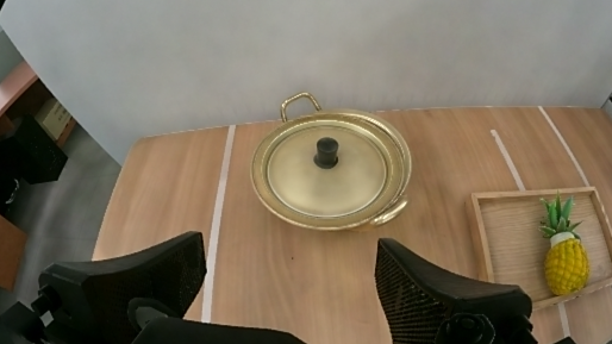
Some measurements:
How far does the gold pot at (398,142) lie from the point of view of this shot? approx. 0.319m
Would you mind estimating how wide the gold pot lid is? approx. 0.166m
